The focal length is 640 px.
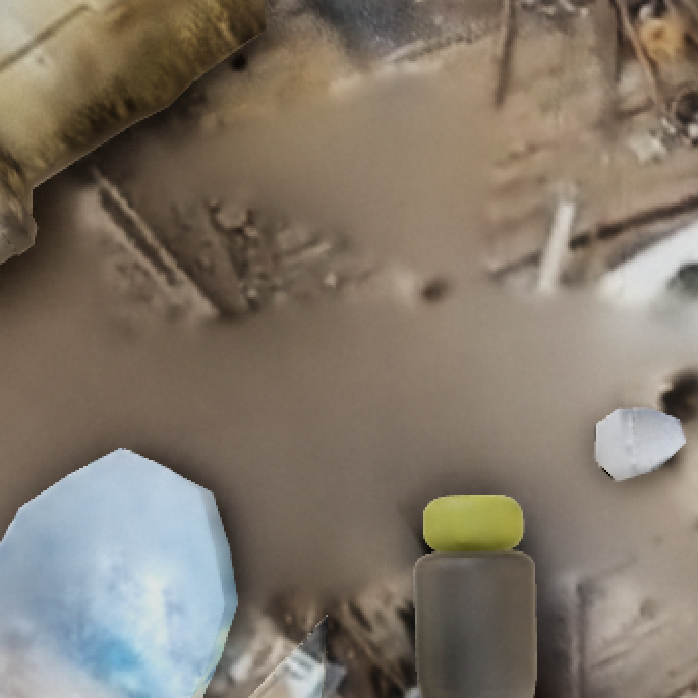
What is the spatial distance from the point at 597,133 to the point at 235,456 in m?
0.14

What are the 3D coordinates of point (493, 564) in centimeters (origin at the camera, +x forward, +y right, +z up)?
(12.9, 3.2, -4.8)

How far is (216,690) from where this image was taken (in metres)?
0.16

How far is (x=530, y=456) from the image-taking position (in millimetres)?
163

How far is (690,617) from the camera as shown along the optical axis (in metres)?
0.14

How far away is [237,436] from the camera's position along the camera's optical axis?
179 millimetres

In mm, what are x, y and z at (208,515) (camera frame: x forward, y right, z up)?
(163, -33, -44)

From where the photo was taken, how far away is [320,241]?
195mm

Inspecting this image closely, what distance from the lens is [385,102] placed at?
0.677 ft

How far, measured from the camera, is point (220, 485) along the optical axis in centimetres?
17.5

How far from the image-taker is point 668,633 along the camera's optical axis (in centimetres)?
14.0

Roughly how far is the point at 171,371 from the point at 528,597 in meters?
0.11

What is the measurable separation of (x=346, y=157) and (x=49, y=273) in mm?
88

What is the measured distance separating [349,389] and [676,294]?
0.311ft

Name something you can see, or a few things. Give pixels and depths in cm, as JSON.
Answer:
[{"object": "pale blue plastic scrap", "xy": [90, 644], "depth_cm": 15.4}]
